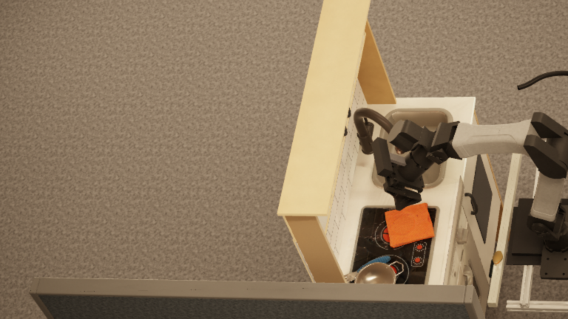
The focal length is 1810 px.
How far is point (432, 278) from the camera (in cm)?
426.0
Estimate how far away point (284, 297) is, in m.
3.96
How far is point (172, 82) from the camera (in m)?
5.71
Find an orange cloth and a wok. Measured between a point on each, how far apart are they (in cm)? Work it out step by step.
Orange cloth: at (415, 218), depth ≈ 435.8 cm
Wok: at (370, 270), depth ≈ 429.4 cm
Gap across the image ≈ 16.4 cm
Depth gap = 435.8 - 429.4 = 6.4 cm
Straight-line distance = sqrt(gap across the image^2 + depth gap^2) = sqrt(16.4^2 + 6.4^2) = 17.6 cm
